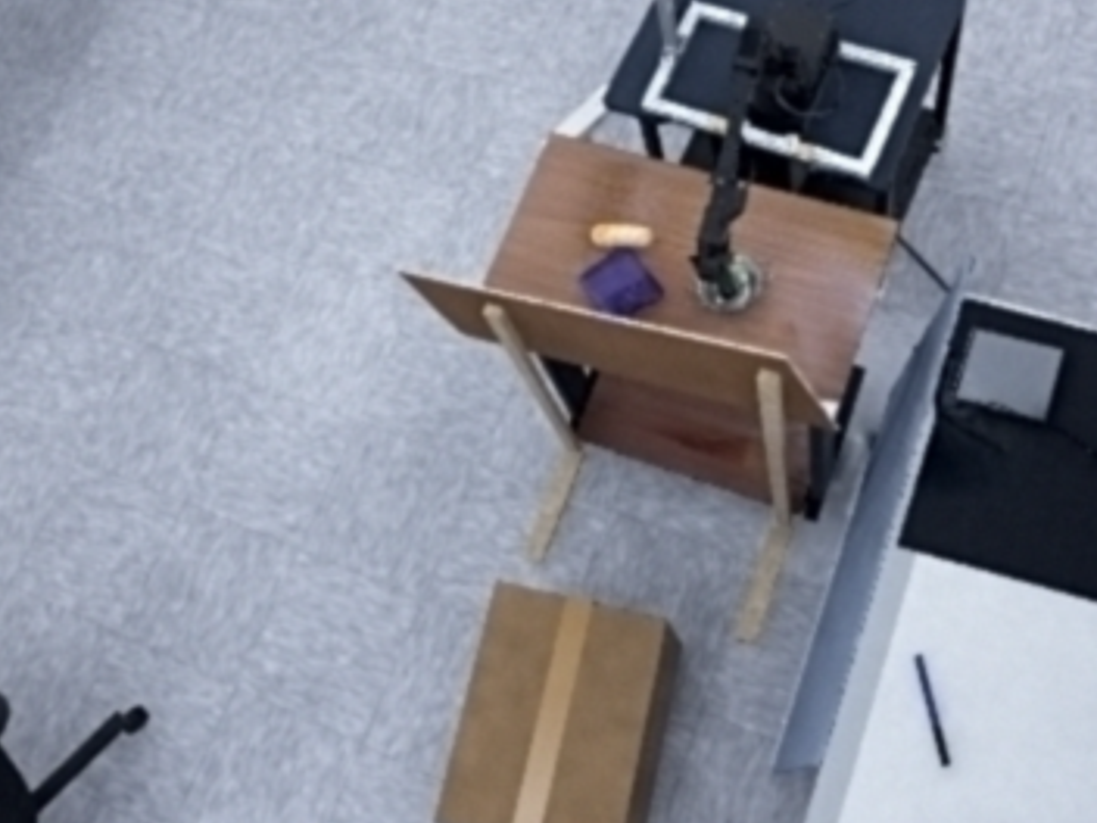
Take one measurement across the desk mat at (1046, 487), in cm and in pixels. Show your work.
Actual size ≈ 38.5 cm
Opposite edges: (1023, 582), (1087, 327)
Size in the image = √((1087 - 1023)² + (582 - 327)²) = 263 px
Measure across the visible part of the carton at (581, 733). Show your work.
Actual size ≈ 36.6 cm
Opposite edges: (464, 705), (660, 752)
Size in the image = √((660 - 464)² + (752 - 705)²) = 202 px
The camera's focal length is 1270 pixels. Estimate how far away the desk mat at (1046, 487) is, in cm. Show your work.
Depth = focal length · actual size / size in the image = 1270 · 38.5 / 263 = 185.9 cm
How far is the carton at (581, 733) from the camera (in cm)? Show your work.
Depth = focal length · actual size / size in the image = 1270 · 36.6 / 202 = 230.1 cm
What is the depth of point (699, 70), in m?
2.234
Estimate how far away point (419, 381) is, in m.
2.818
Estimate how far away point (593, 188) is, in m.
2.122
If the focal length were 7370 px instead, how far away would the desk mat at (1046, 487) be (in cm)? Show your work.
Depth = focal length · actual size / size in the image = 7370 · 38.5 / 263 = 1078.9 cm
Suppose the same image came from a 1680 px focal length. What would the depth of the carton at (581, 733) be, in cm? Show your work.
Depth = focal length · actual size / size in the image = 1680 · 36.6 / 202 = 304.4 cm
